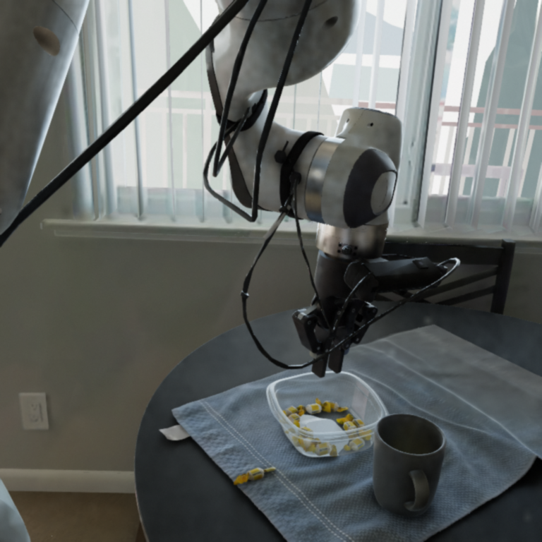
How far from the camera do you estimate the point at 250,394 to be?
986mm

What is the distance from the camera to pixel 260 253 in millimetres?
578

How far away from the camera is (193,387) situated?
3.340ft

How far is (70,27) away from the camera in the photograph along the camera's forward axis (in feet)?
0.71

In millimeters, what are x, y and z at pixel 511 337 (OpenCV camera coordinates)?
(526, 146, 1264)

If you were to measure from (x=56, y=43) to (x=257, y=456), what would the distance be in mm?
726

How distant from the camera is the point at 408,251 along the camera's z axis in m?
1.52

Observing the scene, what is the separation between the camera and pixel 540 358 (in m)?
1.18

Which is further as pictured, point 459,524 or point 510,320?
point 510,320

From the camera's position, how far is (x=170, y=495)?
2.518 feet

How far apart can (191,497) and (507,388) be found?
61.7 cm

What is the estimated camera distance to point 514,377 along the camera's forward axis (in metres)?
1.10

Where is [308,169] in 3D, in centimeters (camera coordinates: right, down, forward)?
(4.0, -10.7, 60.9)

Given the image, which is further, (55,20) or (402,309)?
(402,309)

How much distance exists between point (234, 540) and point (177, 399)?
319 millimetres

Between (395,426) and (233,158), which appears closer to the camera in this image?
(233,158)

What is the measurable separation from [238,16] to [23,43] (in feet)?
0.81

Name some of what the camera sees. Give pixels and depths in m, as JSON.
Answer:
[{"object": "sweet", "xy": [260, 471], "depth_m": 0.797}, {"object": "grey mug", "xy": [411, 489], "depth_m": 0.718}]
